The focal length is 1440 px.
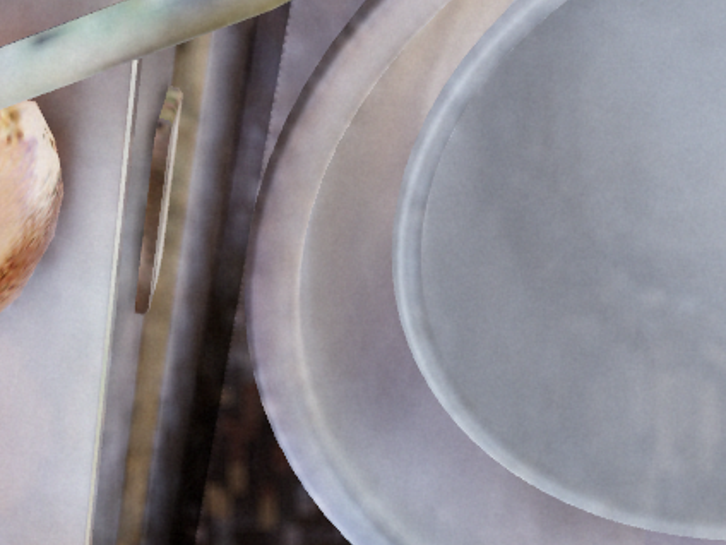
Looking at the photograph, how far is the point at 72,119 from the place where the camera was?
279mm

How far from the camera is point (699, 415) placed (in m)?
0.53

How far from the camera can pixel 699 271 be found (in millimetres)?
547

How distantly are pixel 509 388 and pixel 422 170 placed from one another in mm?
114

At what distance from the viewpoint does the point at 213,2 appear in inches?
5.62

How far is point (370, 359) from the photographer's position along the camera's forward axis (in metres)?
0.50

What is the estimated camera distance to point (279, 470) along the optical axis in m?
0.64

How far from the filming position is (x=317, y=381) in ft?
1.50

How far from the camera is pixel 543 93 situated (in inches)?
19.89

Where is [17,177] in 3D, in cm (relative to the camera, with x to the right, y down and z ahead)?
(-6.2, -1.7, 26.4)

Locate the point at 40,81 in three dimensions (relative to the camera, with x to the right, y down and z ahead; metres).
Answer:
(-0.033, -0.019, 0.148)

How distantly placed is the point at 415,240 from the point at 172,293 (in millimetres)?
84

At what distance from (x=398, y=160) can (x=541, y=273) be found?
7.7cm

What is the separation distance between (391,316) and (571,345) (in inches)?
2.80

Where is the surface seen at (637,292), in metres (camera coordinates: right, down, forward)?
(0.105, 0.008, 0.548)

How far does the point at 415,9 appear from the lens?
14.20 inches
